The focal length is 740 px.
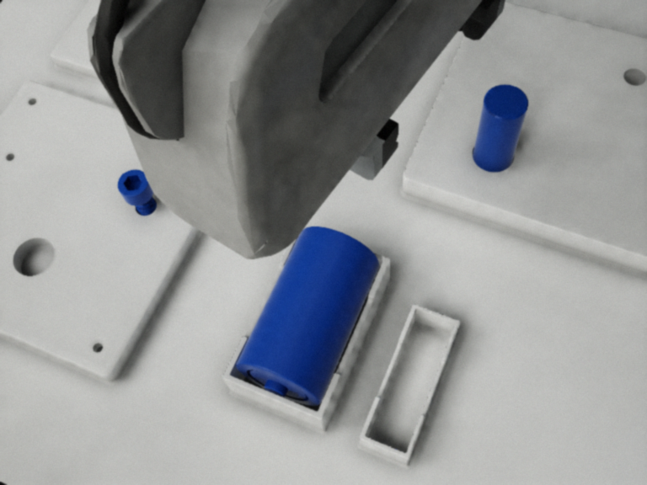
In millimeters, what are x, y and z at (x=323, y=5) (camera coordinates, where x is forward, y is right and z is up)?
(133, 0, 42)

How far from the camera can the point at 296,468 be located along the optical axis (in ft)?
0.880

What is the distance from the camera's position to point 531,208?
0.293 metres

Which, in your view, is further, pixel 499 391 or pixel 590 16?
pixel 590 16

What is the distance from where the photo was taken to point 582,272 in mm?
294

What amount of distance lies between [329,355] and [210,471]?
6.2 cm

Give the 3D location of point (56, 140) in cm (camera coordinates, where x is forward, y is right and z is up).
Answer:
(33.1, -11.9, 4.6)

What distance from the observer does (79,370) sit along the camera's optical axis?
0.952ft

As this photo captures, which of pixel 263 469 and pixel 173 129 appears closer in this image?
pixel 173 129

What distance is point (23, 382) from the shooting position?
0.952 feet

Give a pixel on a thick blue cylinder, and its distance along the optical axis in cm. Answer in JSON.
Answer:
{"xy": [319, 306], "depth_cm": 26.1}

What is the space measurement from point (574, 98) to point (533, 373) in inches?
4.68

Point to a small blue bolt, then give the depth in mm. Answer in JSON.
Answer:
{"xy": [145, 205], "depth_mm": 305}

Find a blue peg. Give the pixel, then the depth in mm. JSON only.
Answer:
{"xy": [494, 151], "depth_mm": 289}

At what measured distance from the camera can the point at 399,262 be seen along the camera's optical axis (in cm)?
30.1

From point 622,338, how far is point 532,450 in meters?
0.056

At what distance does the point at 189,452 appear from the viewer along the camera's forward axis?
0.274 metres

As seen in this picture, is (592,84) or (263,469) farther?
(592,84)

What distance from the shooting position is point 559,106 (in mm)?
313

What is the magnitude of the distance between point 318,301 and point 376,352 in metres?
0.039
